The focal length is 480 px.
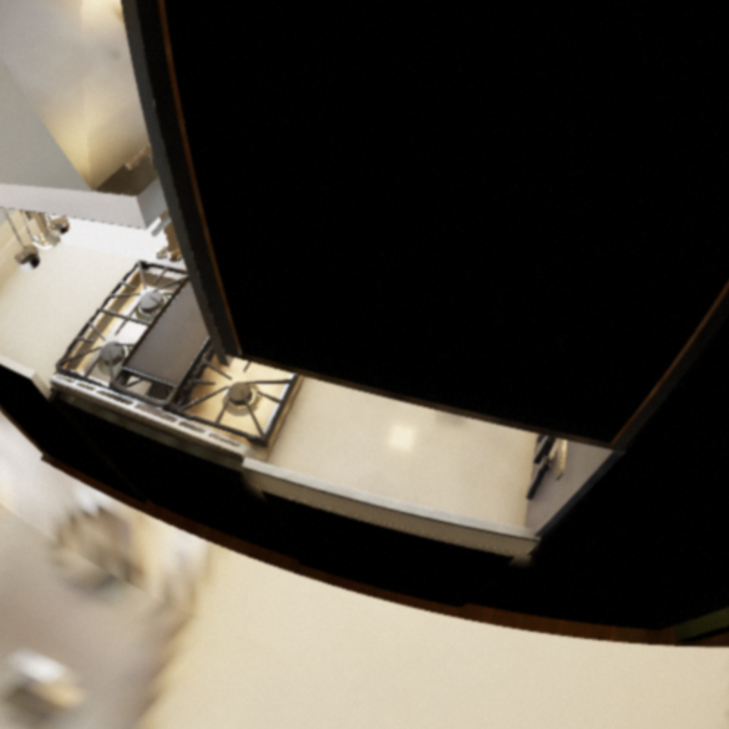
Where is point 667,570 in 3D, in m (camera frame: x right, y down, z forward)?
(0.793, 0.560, 1.019)

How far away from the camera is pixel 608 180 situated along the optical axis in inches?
13.43

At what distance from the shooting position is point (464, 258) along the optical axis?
1.498 feet

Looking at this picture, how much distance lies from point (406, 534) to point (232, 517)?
78.2 cm

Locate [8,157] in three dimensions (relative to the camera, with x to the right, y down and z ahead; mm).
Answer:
(-517, -287, 513)

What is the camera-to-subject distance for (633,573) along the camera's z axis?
1081 millimetres

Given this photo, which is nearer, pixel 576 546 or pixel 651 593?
pixel 576 546

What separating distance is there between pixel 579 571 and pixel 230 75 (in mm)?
1349

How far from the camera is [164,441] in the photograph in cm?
126.2

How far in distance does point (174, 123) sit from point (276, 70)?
0.427 feet

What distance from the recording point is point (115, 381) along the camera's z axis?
1.241 m

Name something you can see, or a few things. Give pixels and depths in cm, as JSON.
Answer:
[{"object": "black griddle plate", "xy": [179, 318], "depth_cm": 139.6}]

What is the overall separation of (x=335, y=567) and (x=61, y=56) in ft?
5.691

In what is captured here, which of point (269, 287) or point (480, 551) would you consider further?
point (480, 551)

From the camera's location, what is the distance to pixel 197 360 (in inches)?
51.08

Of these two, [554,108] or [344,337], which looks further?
[344,337]

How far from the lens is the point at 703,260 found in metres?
0.360

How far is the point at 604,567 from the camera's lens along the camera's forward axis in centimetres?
108.7
